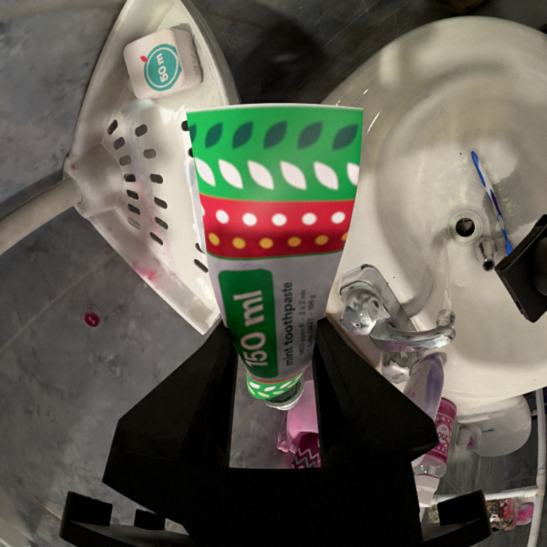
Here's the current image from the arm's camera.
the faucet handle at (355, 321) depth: 11.2 inches
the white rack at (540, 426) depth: 10.8 inches
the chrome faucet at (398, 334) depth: 10.9 inches
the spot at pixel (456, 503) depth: 1.6 inches
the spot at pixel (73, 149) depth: 6.5 inches
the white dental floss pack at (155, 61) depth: 4.4 inches
